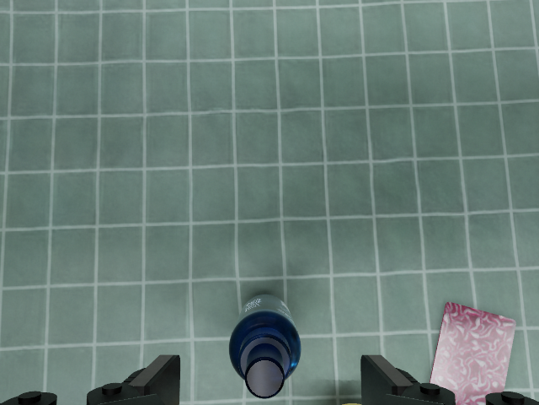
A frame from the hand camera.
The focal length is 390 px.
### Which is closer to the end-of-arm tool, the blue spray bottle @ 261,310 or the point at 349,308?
The blue spray bottle @ 261,310 sits closer.

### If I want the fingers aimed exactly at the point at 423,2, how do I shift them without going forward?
Move the gripper 0.136 m right and 0.267 m up.

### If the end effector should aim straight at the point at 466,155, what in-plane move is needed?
About 0.166 m right and 0.128 m up.

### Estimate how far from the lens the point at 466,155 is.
0.332 m from the camera.

